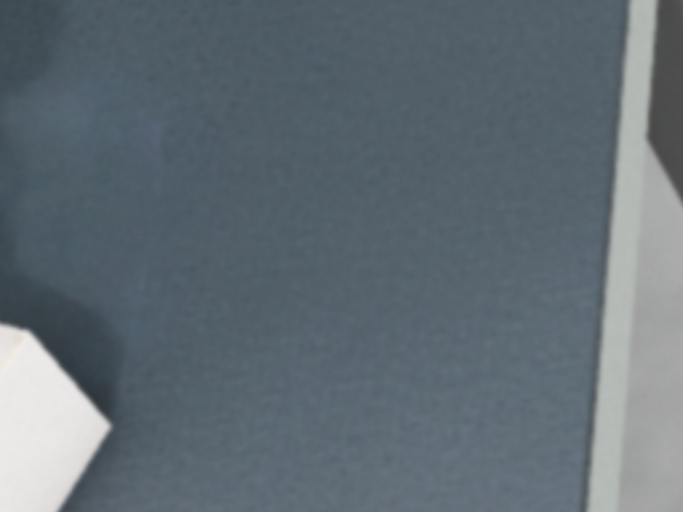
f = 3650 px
How far away from the viewer does the surface at 633,108 sit? 106.7 cm
What's the camera depth reading for the surface at 170,465? 103.9 cm
What's the range from the camera to the surface at 587,430? 98.5 cm
Quick one: depth of the surface at 124,507? 103.6 cm
What's the camera depth reading for the surface at 266,507? 101.4 cm
What depth would a depth sensor at the camera report for the surface at 378,373? 102.7 cm
So is the surface at 646,81 further from the camera than 54 cm, would you say? Return a boolean. True
